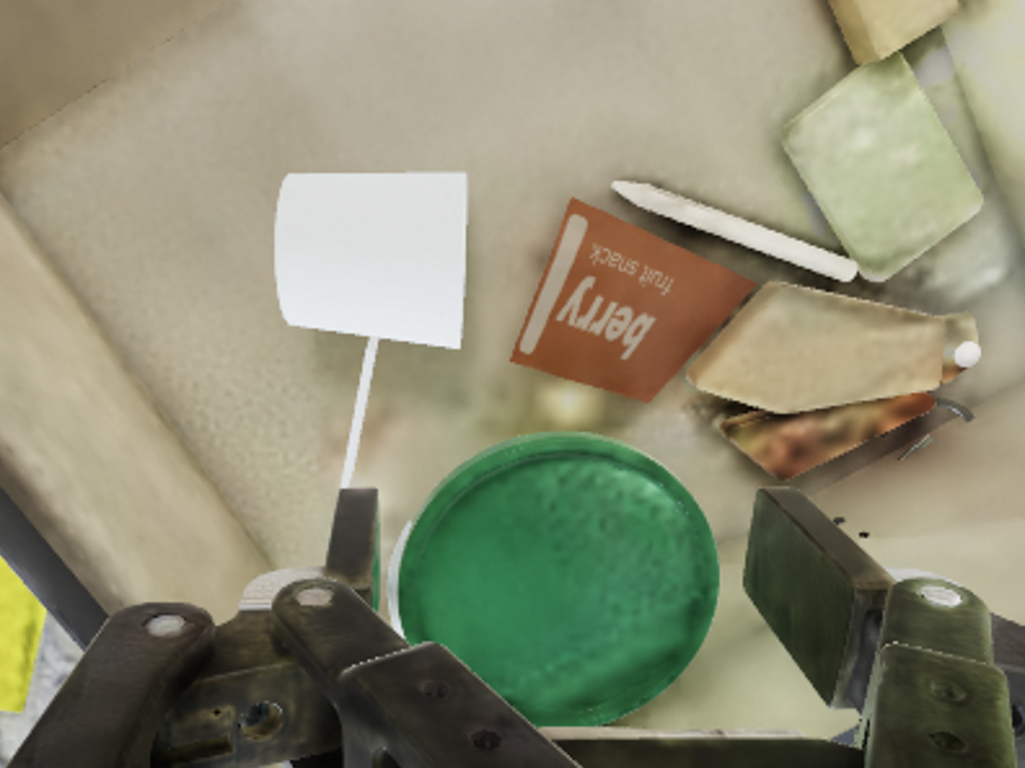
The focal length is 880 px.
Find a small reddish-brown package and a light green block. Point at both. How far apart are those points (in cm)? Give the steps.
Small reddish-brown package: at (586, 316), depth ≈ 28.0 cm
Light green block: at (902, 202), depth ≈ 26.6 cm
Offset in the image plane ≈ 9.8 cm
Depth offset = 28.0 - 26.6 = 1.4 cm
Straight-line distance = √(offset in the image plane² + depth offset²) = √(9.8² + 1.4²) = 9.9 cm
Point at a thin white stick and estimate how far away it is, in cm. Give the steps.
Pixel: (811, 257)
Edges: (611, 183), (855, 273)
Span in the image = √((855 - 611)² + (273 - 183)²) = 260 px
True span ≈ 8.1 cm
Distance from the camera = focal length × true span / span in the image = 880 × 8.1 / 260 = 27.4 cm
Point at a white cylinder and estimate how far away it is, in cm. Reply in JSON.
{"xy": [399, 231], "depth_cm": 23.4}
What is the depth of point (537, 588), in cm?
24.2
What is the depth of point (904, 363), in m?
0.278
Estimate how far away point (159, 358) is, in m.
0.288
